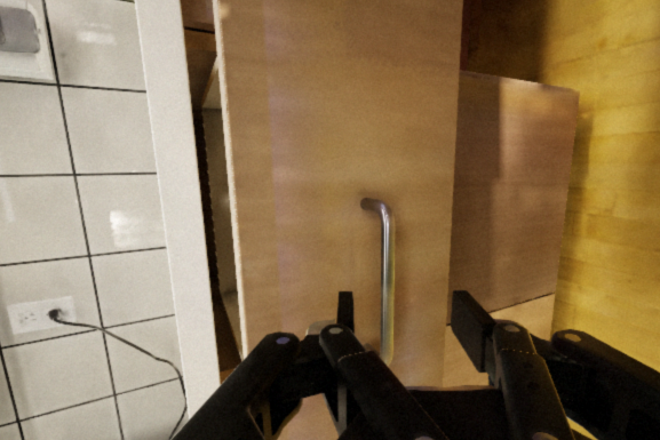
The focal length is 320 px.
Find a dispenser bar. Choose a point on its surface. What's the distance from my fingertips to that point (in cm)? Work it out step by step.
Where the fingertips would meet: at (400, 307), depth ≈ 16.9 cm
Dispenser bar: at (20, 32), depth ≈ 62.1 cm
Forward = object depth − fingertip depth = 62.1 − 16.9 = 45.2 cm
Right of the fingertips ≈ -65.3 cm
Down from the fingertips ≈ -42.6 cm
Straight-line distance = √(forward² + right² + down²) = √(45.2² + (-65.3)² + (-42.6)²) = 90.1 cm
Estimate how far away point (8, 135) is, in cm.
71.9
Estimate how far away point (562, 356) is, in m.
0.112
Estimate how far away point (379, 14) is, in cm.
18.7
